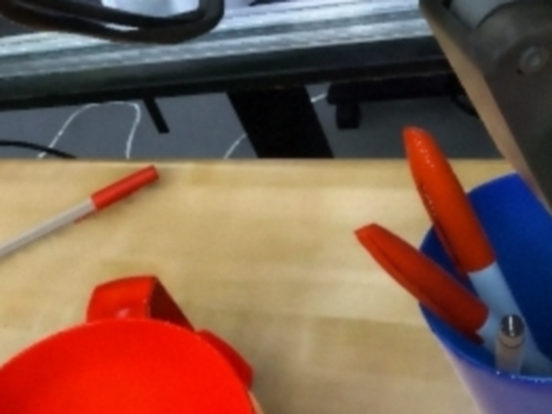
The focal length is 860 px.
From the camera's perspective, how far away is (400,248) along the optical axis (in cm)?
26.6

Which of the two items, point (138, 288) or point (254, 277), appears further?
point (254, 277)

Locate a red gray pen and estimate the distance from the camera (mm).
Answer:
[32,235], 505 mm

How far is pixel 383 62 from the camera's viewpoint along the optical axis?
60.4cm

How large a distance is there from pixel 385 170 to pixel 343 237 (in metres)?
0.047

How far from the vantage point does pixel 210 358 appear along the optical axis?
0.323 m

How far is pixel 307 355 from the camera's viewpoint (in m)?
0.398

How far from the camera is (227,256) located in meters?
0.453

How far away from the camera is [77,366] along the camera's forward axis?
0.354m

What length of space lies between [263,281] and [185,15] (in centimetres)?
18.2

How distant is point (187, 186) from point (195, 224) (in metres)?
0.032

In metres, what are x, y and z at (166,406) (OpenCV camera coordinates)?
(-0.046, 0.083, 0.366)

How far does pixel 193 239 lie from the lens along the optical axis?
46.9cm

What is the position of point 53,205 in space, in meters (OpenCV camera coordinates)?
(-0.138, -0.001, 0.528)

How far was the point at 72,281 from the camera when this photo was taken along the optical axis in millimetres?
478

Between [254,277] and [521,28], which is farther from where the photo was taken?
[254,277]
